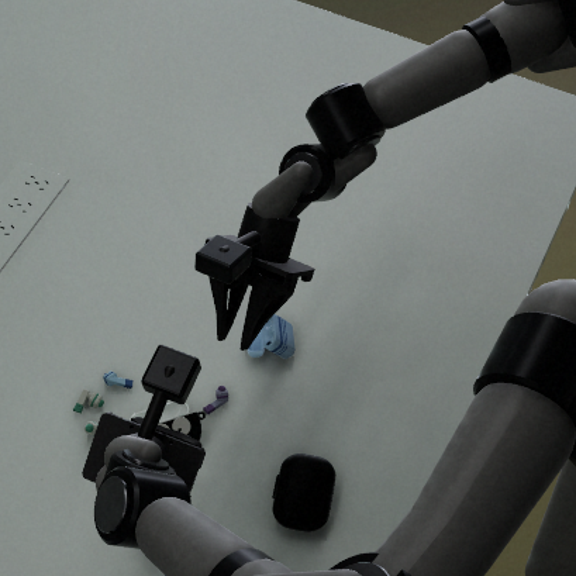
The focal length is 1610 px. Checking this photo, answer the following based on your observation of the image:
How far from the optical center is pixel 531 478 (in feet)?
3.621

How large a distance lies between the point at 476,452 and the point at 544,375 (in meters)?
0.074

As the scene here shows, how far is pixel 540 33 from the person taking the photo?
1.600m

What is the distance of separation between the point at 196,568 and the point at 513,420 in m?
0.262

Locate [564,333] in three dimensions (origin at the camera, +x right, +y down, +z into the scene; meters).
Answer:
(0.195, 0.032, 1.138)

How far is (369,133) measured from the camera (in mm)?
1573

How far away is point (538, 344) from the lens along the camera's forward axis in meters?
1.135

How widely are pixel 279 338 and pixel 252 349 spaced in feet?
0.125

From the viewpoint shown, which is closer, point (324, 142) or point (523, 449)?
point (523, 449)

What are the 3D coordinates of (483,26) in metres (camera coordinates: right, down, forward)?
(0.193, -0.259, 1.601)

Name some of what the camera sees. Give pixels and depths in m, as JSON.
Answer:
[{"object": "black earbud case", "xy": [300, 489], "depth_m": 1.669}]

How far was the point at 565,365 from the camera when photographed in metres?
1.126

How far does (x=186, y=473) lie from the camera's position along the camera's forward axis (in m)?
1.458

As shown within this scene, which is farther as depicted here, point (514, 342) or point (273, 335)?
point (273, 335)

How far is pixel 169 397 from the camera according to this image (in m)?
1.451

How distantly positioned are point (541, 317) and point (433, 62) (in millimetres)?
505

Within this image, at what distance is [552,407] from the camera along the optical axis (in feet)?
3.666

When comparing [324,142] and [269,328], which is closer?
[324,142]
